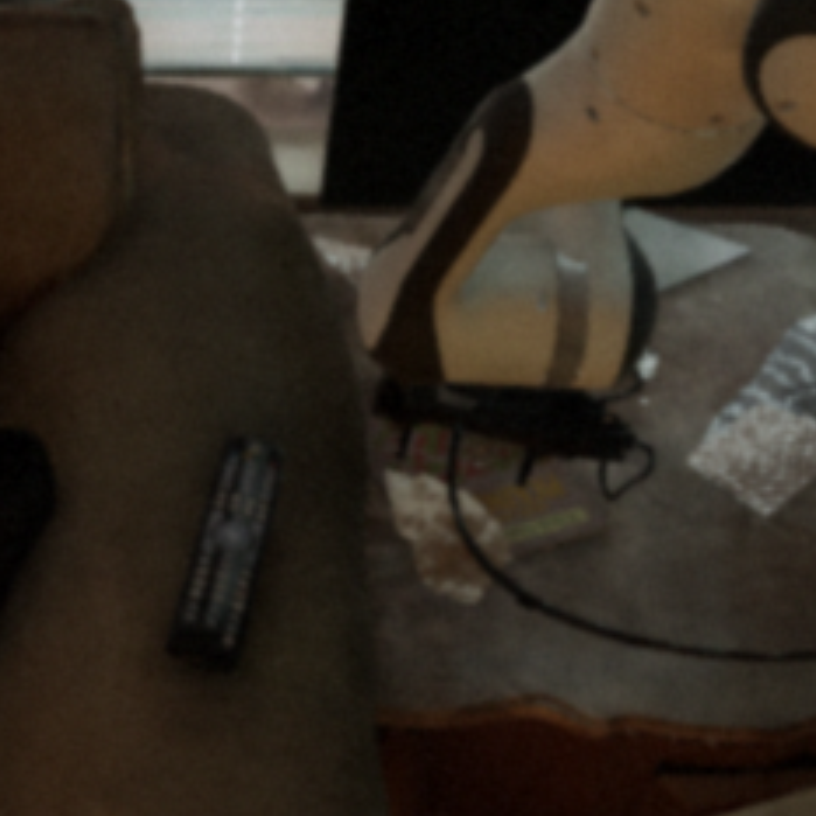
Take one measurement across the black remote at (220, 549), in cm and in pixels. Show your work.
Actual span: about 4.8 cm
Endpoints: (194, 542), (262, 562)
Span in the image = sqrt((262 - 194)^2 + (562 - 542)^2) = 71 px
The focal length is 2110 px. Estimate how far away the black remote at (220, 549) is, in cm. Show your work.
Distance = focal length * actual span / span in the image = 2110 * 4.8 / 71 = 142.6 cm
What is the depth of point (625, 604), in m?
1.629
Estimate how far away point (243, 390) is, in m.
1.591
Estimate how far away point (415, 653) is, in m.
1.586
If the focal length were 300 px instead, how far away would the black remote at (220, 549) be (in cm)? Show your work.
Distance = focal length * actual span / span in the image = 300 * 4.8 / 71 = 20.3 cm
